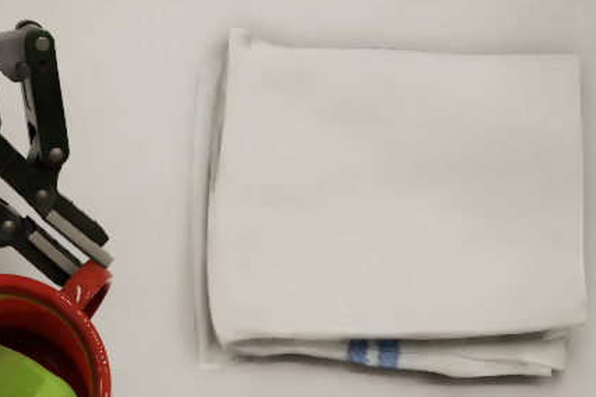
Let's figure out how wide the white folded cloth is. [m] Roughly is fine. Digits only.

0.18

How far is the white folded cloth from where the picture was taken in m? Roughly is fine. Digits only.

1.17

